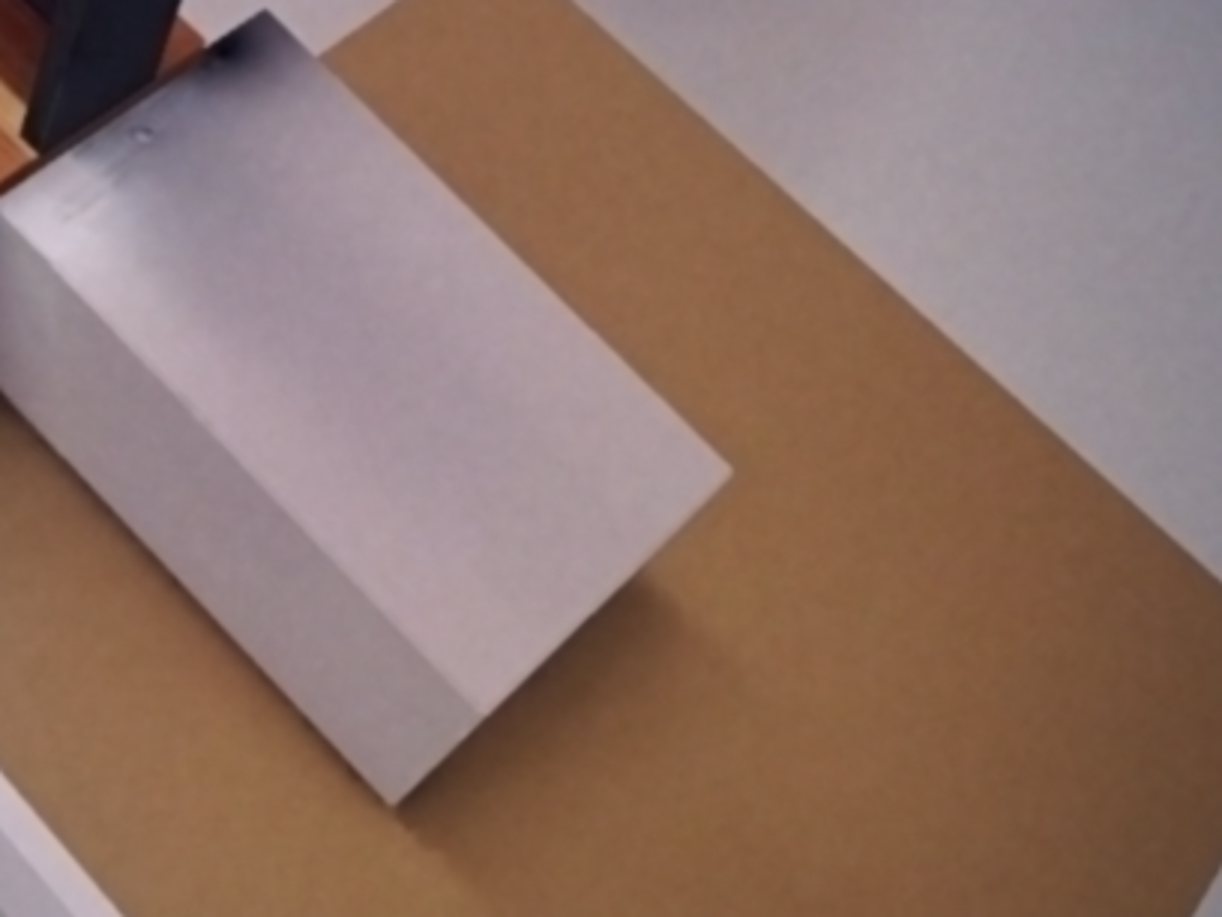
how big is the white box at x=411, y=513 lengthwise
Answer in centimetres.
26.5

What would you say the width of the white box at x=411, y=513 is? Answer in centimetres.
18.9

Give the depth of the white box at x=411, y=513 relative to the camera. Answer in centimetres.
74.2

